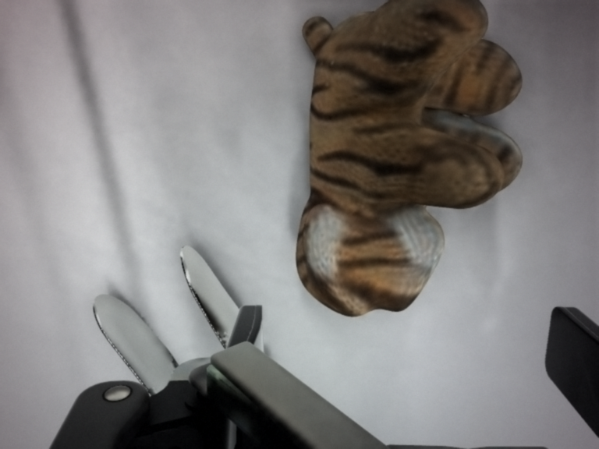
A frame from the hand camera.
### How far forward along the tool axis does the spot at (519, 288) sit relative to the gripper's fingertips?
Estimated 106 mm.

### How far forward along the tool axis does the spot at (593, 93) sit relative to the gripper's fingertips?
Estimated 106 mm.

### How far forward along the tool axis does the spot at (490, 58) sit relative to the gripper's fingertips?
Estimated 78 mm.

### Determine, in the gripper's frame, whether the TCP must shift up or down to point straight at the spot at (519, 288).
In the gripper frame, pointing straight at the spot at (519, 288) requires the gripper to move down.

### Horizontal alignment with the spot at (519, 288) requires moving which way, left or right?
That's right.

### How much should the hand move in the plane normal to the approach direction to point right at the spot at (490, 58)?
Approximately 45 mm to the right and 80 mm up.

